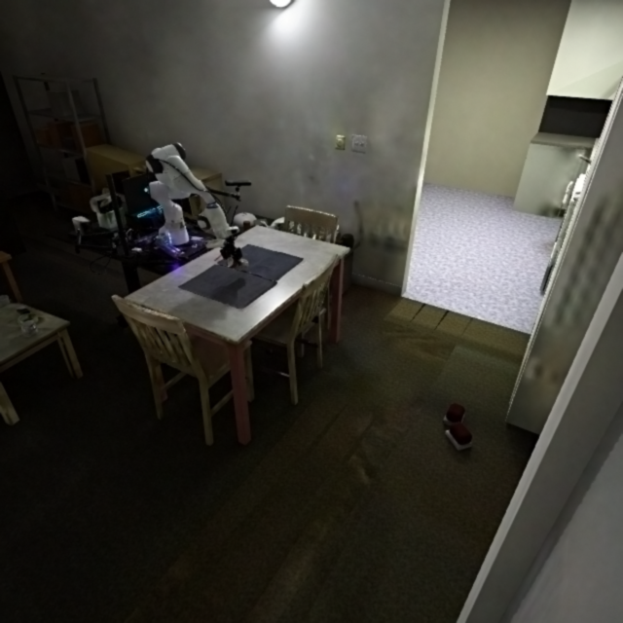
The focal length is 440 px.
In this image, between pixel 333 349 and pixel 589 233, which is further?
pixel 333 349

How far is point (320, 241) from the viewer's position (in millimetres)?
2963

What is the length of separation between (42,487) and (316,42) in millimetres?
3327

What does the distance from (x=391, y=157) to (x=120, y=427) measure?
2627 mm

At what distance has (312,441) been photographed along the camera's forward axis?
97.68 inches

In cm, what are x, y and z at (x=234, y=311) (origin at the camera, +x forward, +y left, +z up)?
(222.1, 39.3, -0.2)

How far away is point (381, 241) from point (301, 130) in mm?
1122

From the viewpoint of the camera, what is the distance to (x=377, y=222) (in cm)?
361.4

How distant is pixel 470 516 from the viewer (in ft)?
6.96

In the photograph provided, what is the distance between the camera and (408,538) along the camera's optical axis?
2016mm

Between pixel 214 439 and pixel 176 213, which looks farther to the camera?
pixel 176 213

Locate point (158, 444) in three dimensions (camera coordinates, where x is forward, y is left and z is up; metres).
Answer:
(2.449, 0.858, -0.744)

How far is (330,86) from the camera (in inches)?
129.58

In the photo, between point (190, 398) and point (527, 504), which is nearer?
point (527, 504)

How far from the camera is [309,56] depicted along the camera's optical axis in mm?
3274

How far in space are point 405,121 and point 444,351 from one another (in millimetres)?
1681

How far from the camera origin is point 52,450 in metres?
2.40
